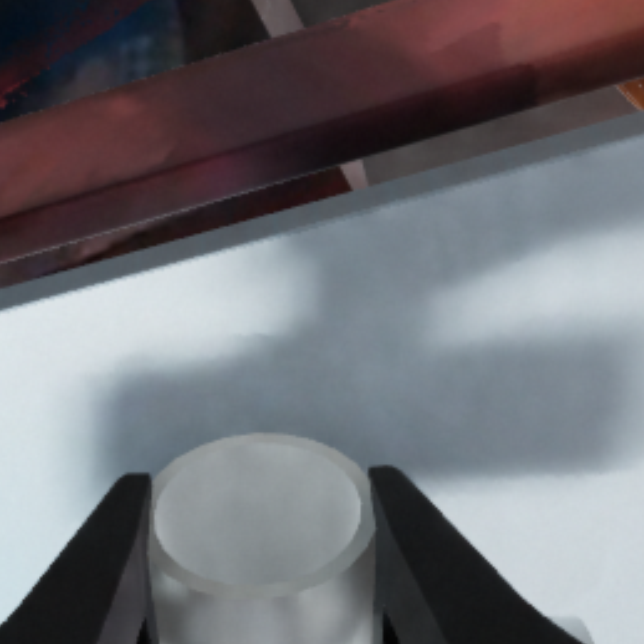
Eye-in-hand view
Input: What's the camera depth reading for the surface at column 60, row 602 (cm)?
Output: Around 8.1 cm
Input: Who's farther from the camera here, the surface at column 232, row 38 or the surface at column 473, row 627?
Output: The surface at column 232, row 38
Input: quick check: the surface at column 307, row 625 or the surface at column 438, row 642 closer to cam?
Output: The surface at column 438, row 642
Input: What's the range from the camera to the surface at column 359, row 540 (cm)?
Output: Around 10.5 cm
